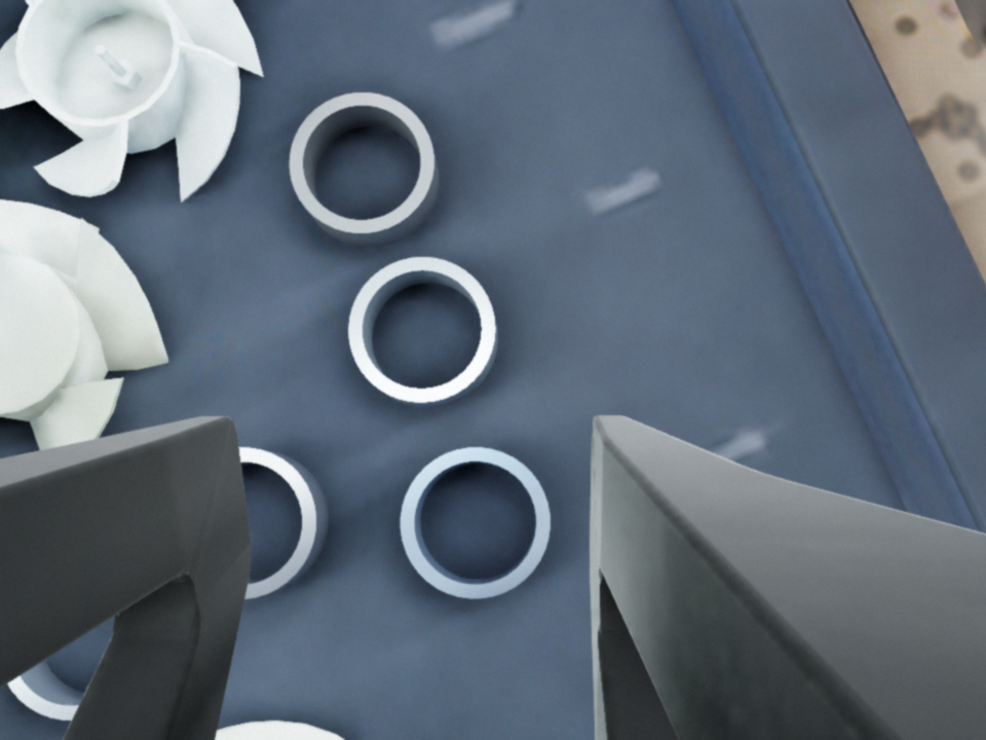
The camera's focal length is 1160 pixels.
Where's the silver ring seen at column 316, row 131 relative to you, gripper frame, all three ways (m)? 0.027 meters left, 0.006 meters up, 0.106 meters forward
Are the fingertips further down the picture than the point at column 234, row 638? No
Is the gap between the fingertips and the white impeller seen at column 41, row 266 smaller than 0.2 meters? Yes
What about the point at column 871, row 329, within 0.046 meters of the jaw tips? No
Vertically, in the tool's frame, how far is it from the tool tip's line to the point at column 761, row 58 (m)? 0.017 meters up
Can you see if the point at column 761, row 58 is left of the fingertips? No
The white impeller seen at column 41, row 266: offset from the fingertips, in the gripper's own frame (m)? 0.068 meters left, 0.011 meters down, 0.087 meters forward
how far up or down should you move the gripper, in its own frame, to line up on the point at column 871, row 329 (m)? 0.023 meters down
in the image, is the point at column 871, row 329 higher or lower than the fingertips Higher
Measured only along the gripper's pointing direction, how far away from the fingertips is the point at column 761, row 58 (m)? 0.110 meters
